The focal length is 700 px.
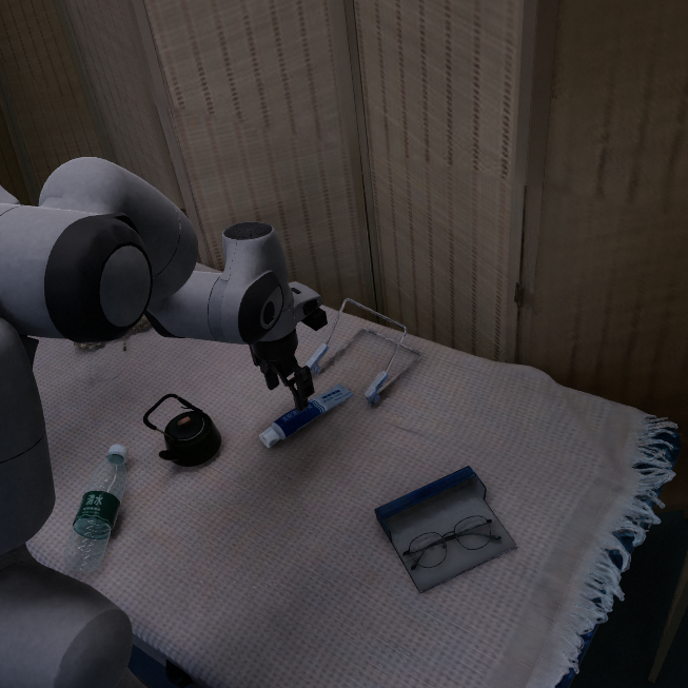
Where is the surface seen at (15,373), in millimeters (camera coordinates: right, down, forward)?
(-256, 23, 546)

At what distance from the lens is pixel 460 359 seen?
52.57 inches

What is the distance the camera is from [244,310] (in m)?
0.93

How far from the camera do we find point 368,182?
1.52 m

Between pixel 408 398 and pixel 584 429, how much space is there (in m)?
0.31

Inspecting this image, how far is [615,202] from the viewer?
119.4cm

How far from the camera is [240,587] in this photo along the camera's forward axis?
1.03m

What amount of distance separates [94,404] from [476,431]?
74.1cm

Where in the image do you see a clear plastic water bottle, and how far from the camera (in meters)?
[93, 527], 1.078 meters

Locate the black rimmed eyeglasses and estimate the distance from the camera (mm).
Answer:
[420,549], 1020 mm

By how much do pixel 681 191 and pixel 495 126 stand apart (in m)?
0.34

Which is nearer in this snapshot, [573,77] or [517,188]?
[573,77]

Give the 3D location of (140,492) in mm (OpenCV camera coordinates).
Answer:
(-347, 254, 1190)

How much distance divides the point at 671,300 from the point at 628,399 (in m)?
0.28

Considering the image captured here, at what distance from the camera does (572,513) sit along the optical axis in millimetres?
1051

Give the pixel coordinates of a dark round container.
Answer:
(196, 445)

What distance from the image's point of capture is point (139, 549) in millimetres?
1102

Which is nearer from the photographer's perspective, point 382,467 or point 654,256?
point 382,467

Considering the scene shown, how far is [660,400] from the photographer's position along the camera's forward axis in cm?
154.0

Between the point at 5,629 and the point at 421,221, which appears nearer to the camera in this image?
the point at 5,629

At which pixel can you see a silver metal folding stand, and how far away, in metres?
[314,369], 1.344 metres
